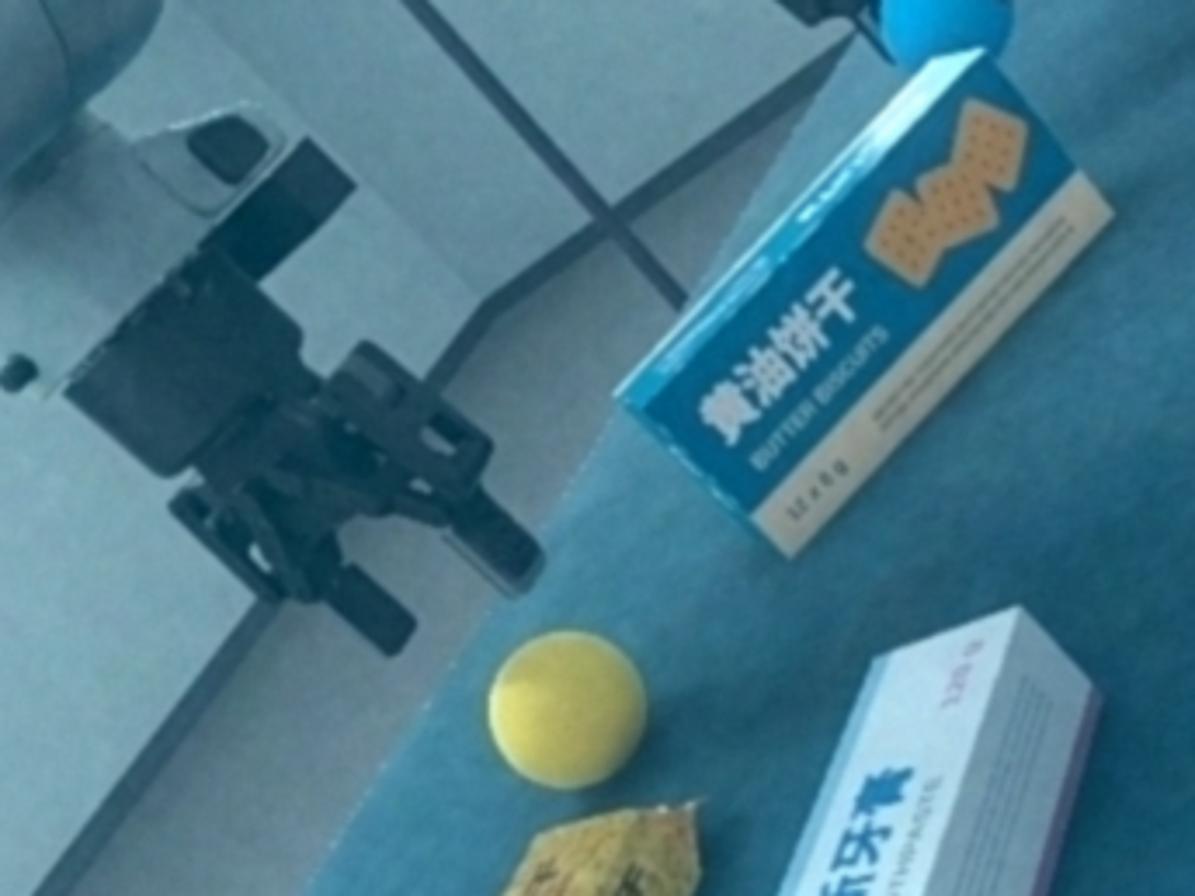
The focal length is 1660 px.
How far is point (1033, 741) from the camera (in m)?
0.436
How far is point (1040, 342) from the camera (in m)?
0.664
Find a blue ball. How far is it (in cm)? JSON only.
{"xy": [932, 1], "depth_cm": 74.7}
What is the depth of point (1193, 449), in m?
0.524
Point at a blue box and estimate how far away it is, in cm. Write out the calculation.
Location: (891, 328)
Edges: (696, 482), (1041, 121)
Size in pixels = sqrt((1041 - 696)**2 + (482 - 121)**2) = 499 px
Real size ~ 20.6 cm
Depth = focal length * real size / size in pixels = 1660 * 20.6 / 499 = 68.5 cm
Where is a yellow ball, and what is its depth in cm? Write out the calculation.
Location: (588, 696)
Edges: (514, 764), (621, 656)
Size in pixels = sqrt((621 - 514)**2 + (764 - 656)**2) = 152 px
Real size ~ 5.9 cm
Depth = focal length * real size / size in pixels = 1660 * 5.9 / 152 = 64.4 cm
